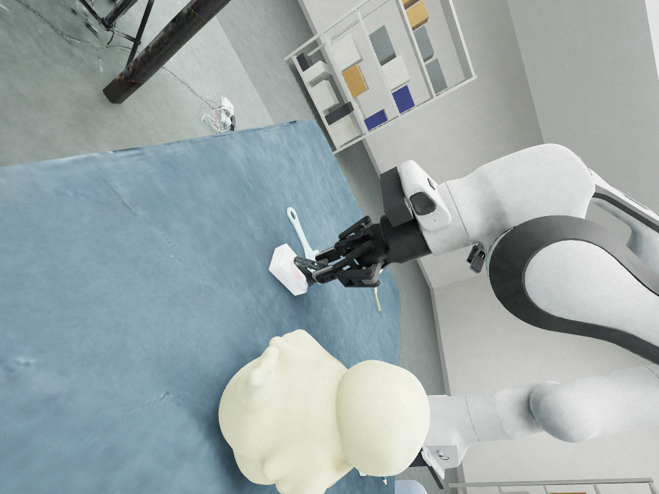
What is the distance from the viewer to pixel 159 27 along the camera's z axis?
1649mm

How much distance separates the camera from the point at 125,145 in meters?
1.197

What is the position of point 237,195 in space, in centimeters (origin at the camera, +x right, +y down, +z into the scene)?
(-14.3, -8.0, 45.4)

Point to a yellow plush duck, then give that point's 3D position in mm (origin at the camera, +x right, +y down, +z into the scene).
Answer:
(322,429), at (-6, 154, 248)

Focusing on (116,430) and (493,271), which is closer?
(116,430)

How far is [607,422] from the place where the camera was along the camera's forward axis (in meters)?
0.605

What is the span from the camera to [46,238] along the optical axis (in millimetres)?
224

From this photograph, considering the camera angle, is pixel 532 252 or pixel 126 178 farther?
pixel 126 178

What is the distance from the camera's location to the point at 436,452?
77.2cm

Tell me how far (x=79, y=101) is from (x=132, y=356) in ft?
4.267

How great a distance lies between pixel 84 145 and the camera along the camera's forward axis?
105.0 cm

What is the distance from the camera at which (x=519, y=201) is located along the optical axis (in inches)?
12.49

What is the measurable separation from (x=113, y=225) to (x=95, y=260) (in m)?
0.040

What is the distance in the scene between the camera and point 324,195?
791 mm

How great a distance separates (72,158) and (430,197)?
35.1 centimetres

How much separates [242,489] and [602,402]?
74.0cm

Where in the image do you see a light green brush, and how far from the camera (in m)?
(306, 247), 0.584 m

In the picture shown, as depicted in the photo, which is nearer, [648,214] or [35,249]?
[35,249]

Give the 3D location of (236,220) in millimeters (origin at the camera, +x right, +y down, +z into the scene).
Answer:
(-137, -38, 431)
